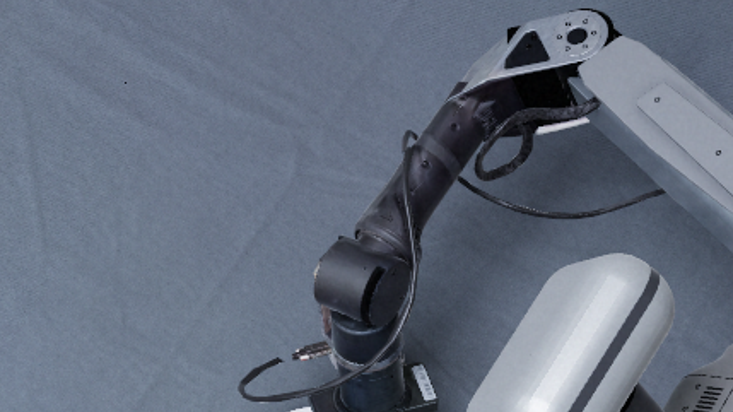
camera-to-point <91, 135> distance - 3.66 meters
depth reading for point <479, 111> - 3.37 meters
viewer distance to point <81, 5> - 3.72 meters
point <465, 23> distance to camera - 3.73 meters
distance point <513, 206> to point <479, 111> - 0.15 meters
